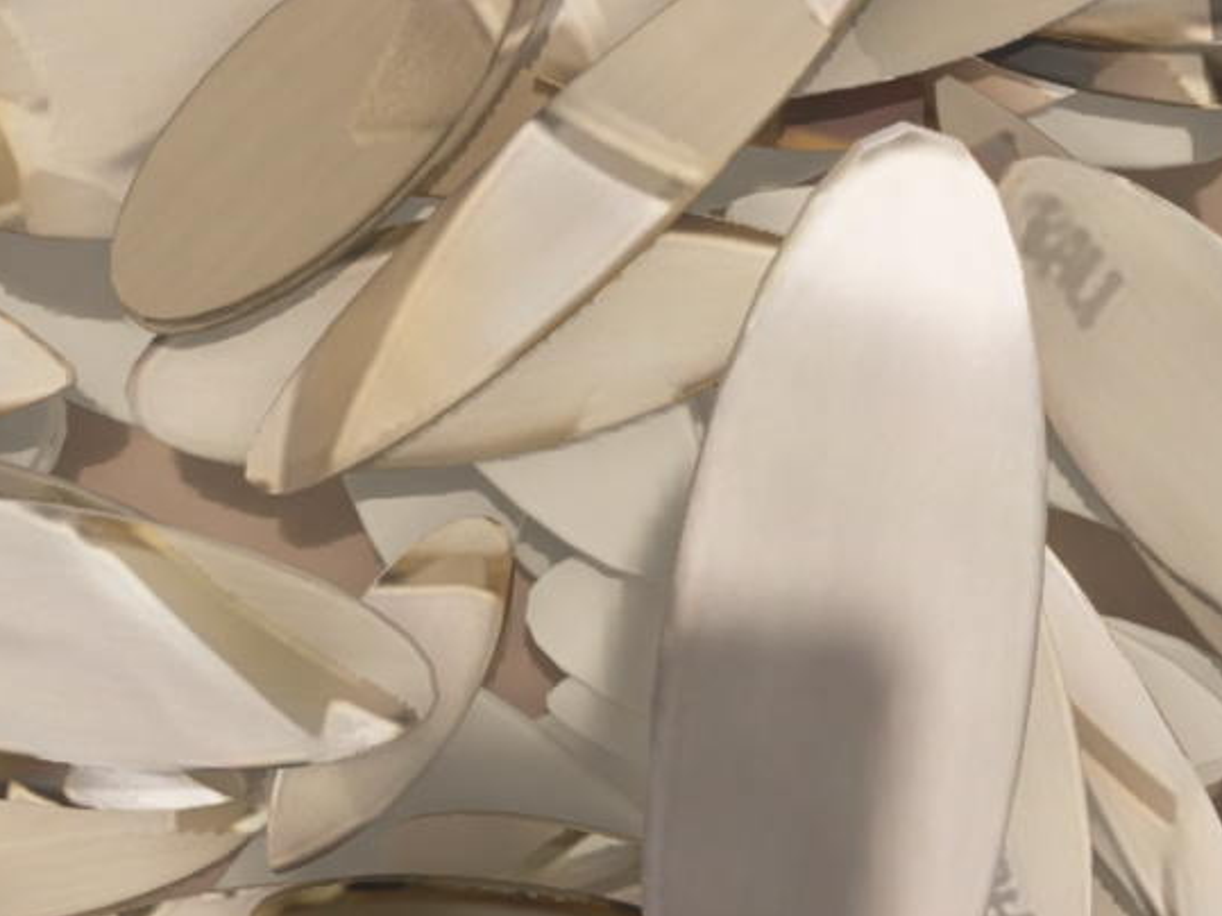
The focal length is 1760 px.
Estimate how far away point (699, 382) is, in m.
0.21
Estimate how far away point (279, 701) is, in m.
0.23
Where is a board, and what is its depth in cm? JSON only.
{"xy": [794, 898], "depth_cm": 14.2}
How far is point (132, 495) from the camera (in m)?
0.27
